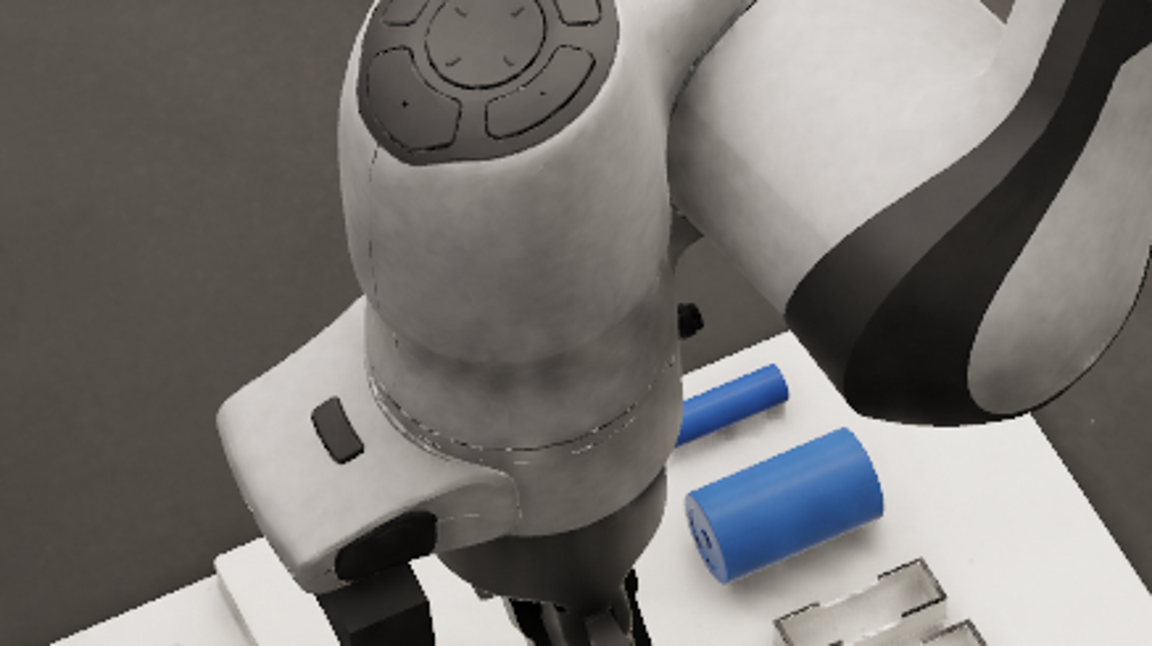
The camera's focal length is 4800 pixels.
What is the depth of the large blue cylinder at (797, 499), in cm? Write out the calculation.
Real span ≈ 6.3 cm
Edges: (696, 542), (874, 467)
Apparent span = sqrt((874 - 696)^2 + (542 - 467)^2) = 193 px
Distance = focal length * real span / apparent span = 4800 * 6.3 / 193 = 156.7 cm
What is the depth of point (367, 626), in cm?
136.7
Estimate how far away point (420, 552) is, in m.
1.37
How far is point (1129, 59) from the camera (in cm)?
121.2
